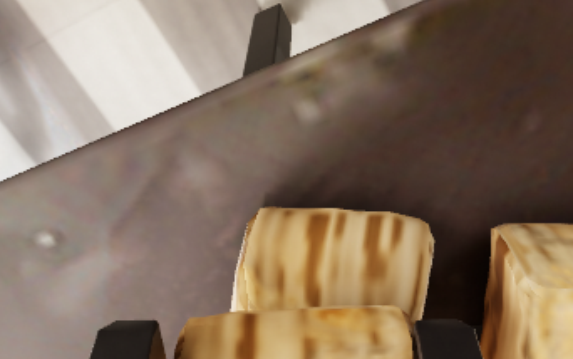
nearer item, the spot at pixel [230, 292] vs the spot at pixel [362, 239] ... the spot at pixel [362, 239]
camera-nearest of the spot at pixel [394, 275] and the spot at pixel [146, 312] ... the spot at pixel [394, 275]
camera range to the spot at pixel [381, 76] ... 12.4 cm
